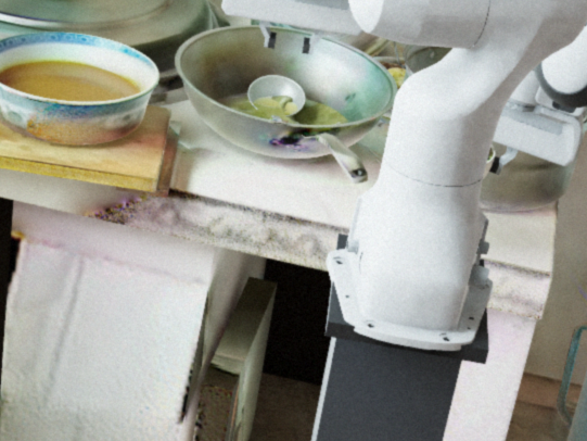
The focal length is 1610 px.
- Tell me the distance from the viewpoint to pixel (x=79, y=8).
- 2.50 m
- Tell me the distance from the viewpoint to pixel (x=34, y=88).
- 2.27 m
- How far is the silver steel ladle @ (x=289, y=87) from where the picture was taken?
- 2.48 m
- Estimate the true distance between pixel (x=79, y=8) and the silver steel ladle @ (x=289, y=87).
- 0.35 m
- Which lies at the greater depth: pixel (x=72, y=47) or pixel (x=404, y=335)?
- pixel (x=72, y=47)
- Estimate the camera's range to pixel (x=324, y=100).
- 2.49 m
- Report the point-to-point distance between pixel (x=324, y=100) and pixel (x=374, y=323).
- 0.86 m
